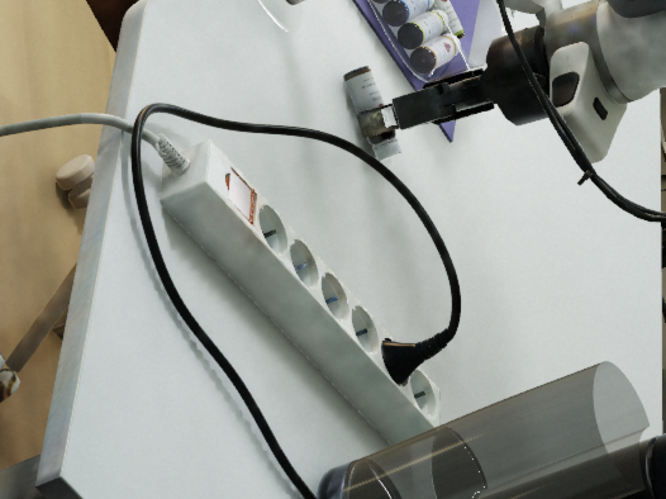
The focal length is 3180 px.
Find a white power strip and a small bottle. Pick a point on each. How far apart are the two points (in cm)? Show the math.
White power strip: pixel (238, 236), depth ≈ 230.2 cm
Small bottle: pixel (358, 91), depth ≈ 262.7 cm
Offset in the image plane ≈ 15.4 cm
Depth offset = 262.7 - 230.2 = 32.5 cm
Distance = √(offset in the image plane² + depth offset²) = √(15.4² + 32.5²) = 36.0 cm
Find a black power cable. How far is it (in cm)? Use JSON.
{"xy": [238, 383], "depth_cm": 225.8}
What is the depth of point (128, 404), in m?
2.14
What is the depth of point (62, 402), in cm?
208.9
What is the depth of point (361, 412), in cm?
243.1
